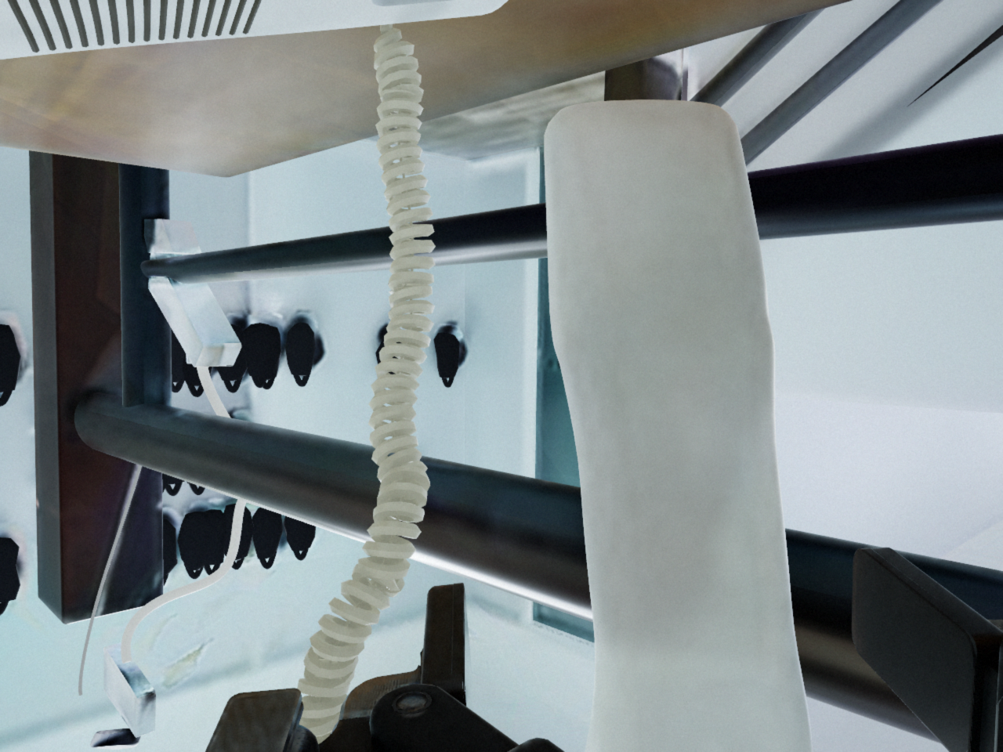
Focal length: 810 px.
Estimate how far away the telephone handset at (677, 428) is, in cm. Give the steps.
Actual size ~ 4.4 cm
Edges: (574, 437), (775, 420)
Apparent size = sqrt((775 - 574)**2 + (437 - 420)**2) = 202 px
Distance = focal length * actual size / apparent size = 810 * 4.4 / 202 = 17.6 cm
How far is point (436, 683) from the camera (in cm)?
11.9
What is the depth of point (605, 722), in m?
0.174
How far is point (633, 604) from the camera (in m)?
0.170
